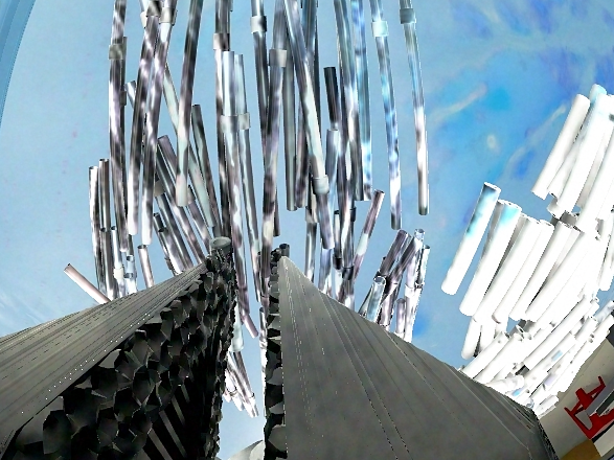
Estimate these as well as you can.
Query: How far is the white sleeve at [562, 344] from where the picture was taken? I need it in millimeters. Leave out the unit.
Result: 114
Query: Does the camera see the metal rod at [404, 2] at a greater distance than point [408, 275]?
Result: no
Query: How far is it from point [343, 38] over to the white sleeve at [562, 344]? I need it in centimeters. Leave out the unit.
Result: 15.3
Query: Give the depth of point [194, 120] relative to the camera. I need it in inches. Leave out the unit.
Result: 3.1
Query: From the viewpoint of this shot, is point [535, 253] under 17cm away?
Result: yes
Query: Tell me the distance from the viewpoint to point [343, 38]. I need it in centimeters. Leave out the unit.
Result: 7.0
